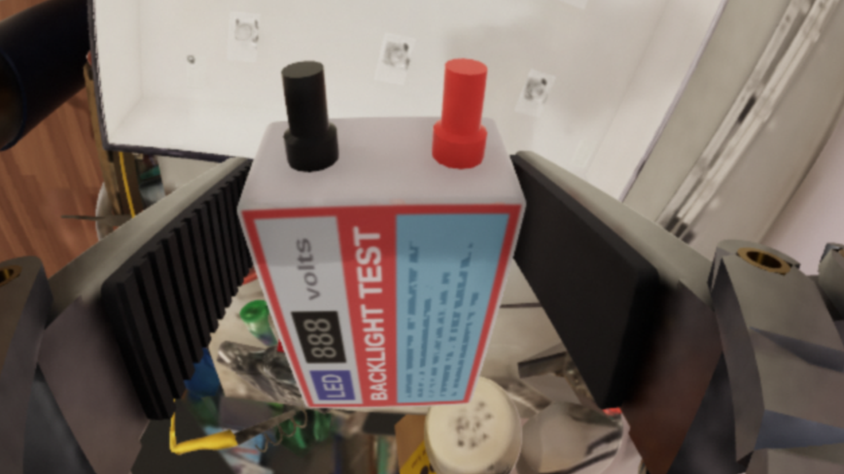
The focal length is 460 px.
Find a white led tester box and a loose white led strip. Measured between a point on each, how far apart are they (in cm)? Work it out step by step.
White led tester box: at (362, 243), depth ≈ 9.2 cm
Loose white led strip: at (704, 159), depth ≈ 42.2 cm
Difference in the image plane ≈ 35.4 cm
Depth difference = 42.2 - 9.2 = 33.0 cm
Total distance = √(difference in the image plane² + depth difference²) = √(35.4² + 33.0²) = 48.4 cm
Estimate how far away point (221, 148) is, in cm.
38.3
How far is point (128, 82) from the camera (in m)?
0.336
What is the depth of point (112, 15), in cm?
28.2
